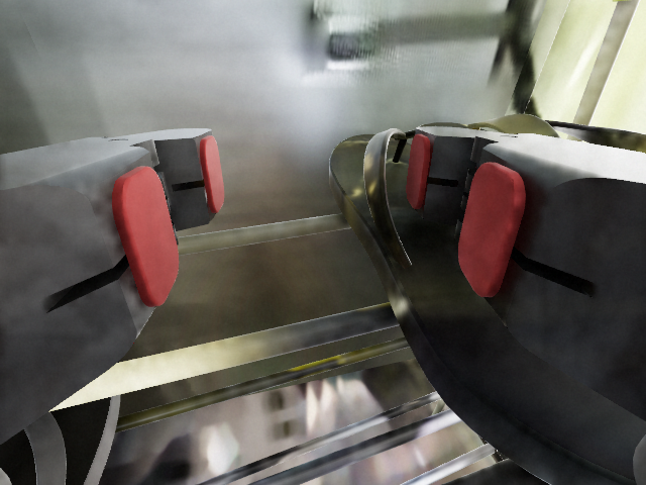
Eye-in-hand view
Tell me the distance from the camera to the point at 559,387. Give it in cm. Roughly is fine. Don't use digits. nine centimetres
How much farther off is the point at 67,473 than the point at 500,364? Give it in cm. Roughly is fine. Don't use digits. twelve centimetres
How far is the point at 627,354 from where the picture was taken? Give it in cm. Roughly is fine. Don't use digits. five centimetres
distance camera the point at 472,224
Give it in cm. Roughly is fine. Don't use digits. nine centimetres
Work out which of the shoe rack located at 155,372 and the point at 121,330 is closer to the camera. the point at 121,330
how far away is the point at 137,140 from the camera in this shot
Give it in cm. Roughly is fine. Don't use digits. ten centimetres
